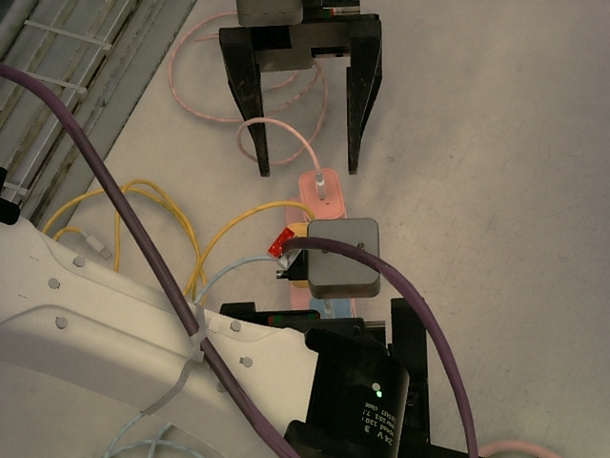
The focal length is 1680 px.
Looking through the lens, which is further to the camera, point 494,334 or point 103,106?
point 103,106

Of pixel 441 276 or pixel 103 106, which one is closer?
pixel 441 276

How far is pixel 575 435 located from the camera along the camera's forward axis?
112.6 centimetres

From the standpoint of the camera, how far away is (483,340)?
46.07 inches

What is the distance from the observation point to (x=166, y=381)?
31.91 inches

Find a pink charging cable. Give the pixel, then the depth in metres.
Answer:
(316,163), 1.135 metres

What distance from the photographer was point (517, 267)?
3.934 ft

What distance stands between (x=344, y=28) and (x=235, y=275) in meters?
0.202

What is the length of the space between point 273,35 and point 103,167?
0.392m

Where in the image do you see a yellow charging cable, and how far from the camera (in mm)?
[196, 273], 1117 mm

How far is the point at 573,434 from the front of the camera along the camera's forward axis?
112.7 cm

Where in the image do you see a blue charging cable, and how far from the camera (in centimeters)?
[126,426], 108.7 centimeters

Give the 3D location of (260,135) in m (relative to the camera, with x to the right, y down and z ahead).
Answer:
(-0.031, -0.066, 1.176)

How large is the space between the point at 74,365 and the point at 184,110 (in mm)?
512

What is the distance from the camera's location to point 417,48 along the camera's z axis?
1312 millimetres

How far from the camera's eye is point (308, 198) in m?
1.161

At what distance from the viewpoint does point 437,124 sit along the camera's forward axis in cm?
127.1

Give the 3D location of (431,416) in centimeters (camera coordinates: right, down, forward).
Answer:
(8.6, 12.7, 114.2)

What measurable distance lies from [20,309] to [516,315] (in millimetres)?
486

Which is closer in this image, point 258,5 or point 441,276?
point 258,5
